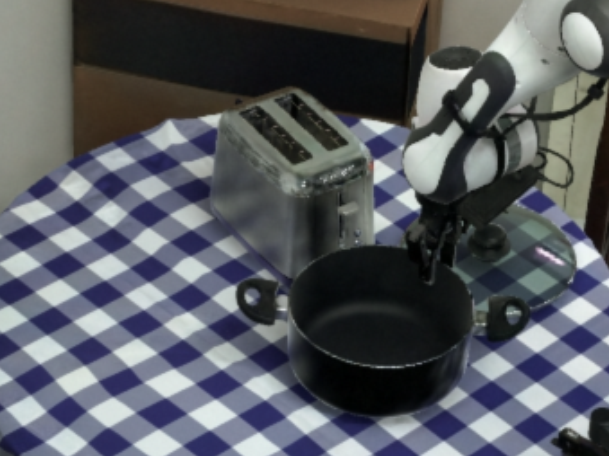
Looking through the camera, the silver toaster at column 299, row 198 is about 3.74 meters away.
A string stretched from the silver toaster at column 299, row 198 to the black cooking pot at column 354, row 363 would measure 0.28 meters.
A straight line from the point at column 18, row 167 to the point at column 317, row 47 would be 0.50 meters long.
Weighing the point at column 263, row 451 against the point at column 18, row 167 for camera distance, the nearer is the point at column 263, row 451.
